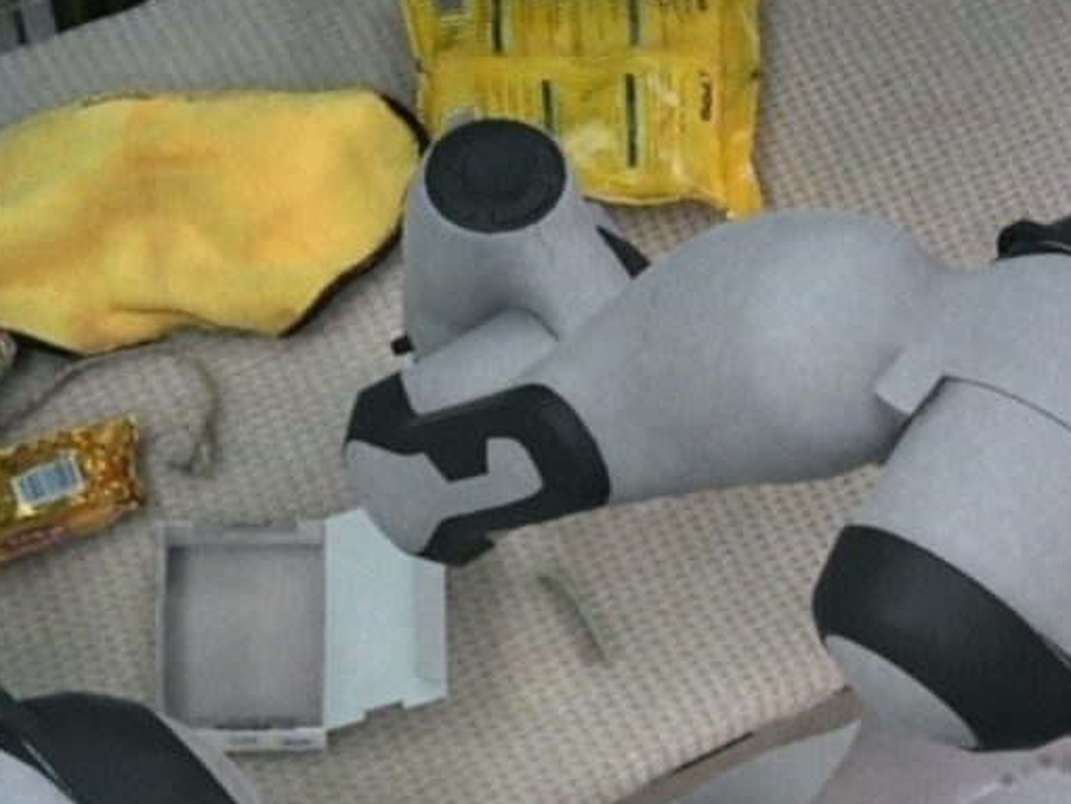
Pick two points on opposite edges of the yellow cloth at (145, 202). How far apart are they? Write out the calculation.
Real span ≈ 14.9 cm
Edges: (136, 90), (158, 337)
Apparent span = √((158 − 136)² + (337 − 90)²) = 248 px
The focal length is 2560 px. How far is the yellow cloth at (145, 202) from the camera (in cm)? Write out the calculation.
Distance = focal length × real span / apparent span = 2560 × 14.9 / 248 = 153.8 cm
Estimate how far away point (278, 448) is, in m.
1.558
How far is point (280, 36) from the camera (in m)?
1.650
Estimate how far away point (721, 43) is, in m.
1.648
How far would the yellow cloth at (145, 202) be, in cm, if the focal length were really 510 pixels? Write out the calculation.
Distance = focal length × real span / apparent span = 510 × 14.9 / 248 = 30.6 cm
